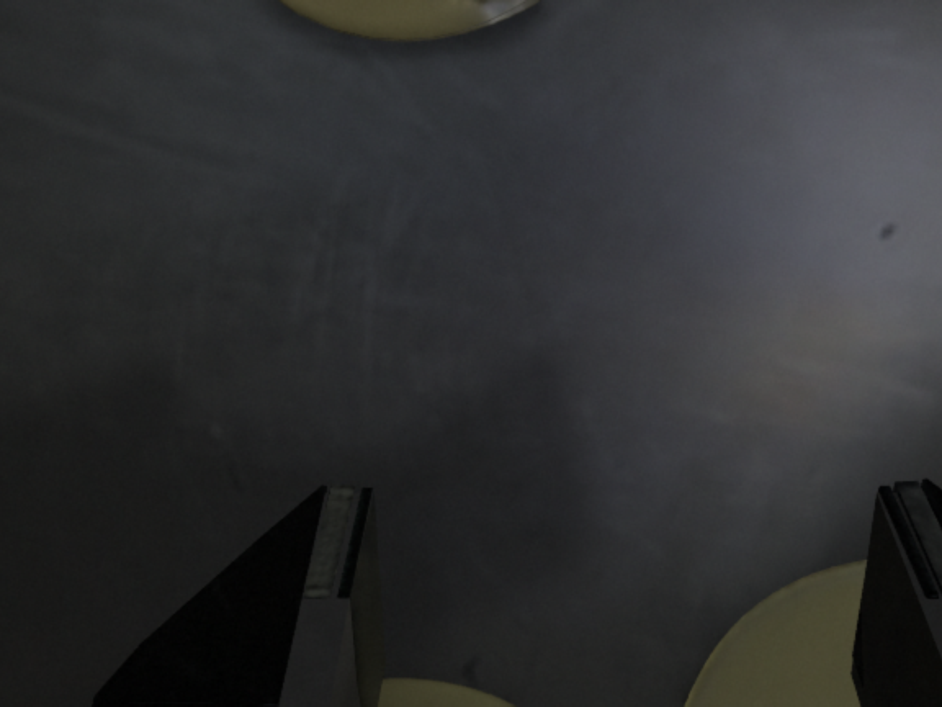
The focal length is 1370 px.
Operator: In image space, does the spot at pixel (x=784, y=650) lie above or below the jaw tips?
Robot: below
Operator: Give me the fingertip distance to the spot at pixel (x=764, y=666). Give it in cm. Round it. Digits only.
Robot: 9
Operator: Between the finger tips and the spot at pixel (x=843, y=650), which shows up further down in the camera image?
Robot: the spot at pixel (x=843, y=650)
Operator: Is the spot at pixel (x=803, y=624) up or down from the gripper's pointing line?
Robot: down
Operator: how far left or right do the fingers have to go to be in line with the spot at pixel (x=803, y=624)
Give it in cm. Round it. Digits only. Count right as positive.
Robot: 4
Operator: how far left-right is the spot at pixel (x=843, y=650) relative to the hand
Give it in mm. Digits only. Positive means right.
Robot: 46
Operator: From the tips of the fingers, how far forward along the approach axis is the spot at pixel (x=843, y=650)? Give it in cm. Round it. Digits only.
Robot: 6
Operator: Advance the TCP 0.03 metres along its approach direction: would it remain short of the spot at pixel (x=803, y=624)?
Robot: yes
